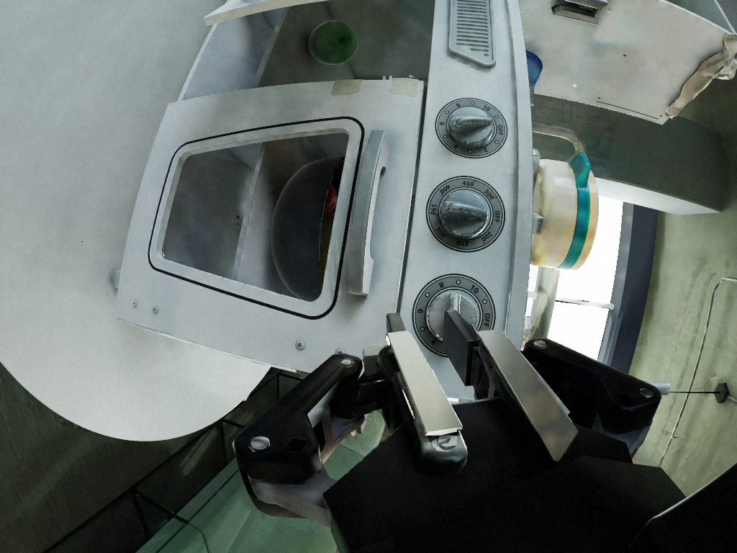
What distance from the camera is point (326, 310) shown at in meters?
0.252

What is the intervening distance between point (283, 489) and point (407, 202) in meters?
0.214

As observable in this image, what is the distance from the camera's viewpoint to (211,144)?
298 mm

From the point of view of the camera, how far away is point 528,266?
0.224 meters

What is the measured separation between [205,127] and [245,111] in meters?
0.049

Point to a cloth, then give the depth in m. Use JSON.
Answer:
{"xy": [684, 96], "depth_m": 0.360}

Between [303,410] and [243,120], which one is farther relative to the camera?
[243,120]

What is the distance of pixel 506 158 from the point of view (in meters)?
0.241

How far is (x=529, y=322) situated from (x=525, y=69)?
0.226 m

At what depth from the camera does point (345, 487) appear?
0.225ft

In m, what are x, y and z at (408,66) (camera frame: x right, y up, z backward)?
(0.073, 0.382, -0.544)

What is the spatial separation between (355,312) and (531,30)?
492 mm

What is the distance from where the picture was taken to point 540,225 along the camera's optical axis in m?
0.285

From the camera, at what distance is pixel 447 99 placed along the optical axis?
0.843ft

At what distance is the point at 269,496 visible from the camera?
3.00 inches

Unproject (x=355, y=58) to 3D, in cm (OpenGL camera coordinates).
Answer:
(-2.3, 39.7, -54.1)

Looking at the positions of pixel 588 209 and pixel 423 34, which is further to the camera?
pixel 423 34

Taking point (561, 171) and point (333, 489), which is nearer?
point (333, 489)
